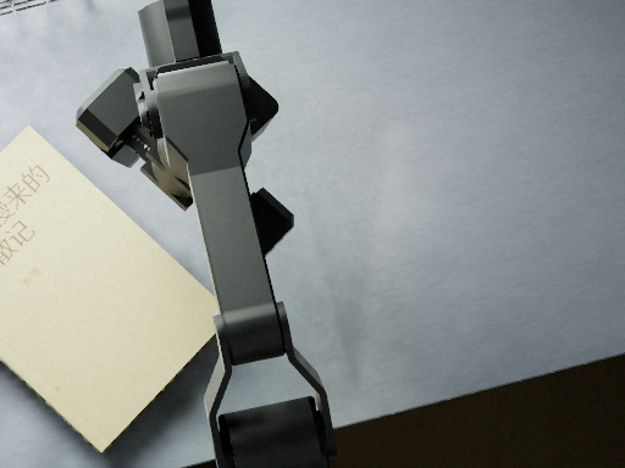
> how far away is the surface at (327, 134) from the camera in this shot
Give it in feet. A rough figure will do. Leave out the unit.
7
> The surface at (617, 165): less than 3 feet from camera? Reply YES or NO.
NO.
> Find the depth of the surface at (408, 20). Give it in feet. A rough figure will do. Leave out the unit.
7
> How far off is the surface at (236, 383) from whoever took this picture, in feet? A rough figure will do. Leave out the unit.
7
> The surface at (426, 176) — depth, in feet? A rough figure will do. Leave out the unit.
7
